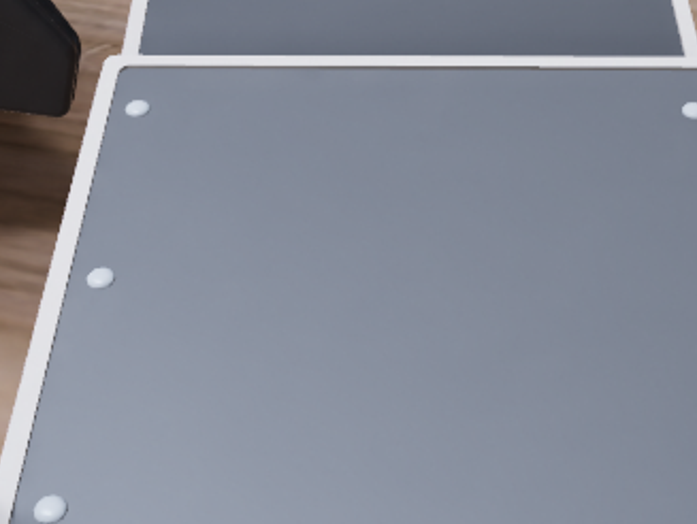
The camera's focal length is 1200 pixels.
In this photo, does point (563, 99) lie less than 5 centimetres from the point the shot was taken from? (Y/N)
N.
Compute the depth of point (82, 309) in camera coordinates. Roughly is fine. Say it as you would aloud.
Ten centimetres.
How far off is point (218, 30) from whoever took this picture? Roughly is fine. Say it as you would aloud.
Thirteen centimetres.
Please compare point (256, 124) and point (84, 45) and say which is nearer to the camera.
Point (256, 124).
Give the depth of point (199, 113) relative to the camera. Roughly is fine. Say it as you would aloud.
Eleven centimetres.
